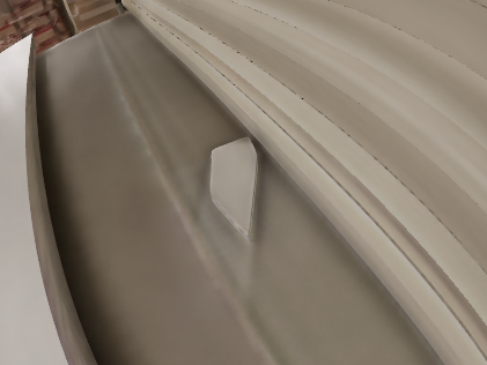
Q: I need the width of the small cardboard scrap.
A: 0.013 m
Q: How far is the small cardboard scrap from where the picture was taken?
1: 0.074 m 2: 0.112 m 3: 0.049 m
A: 1
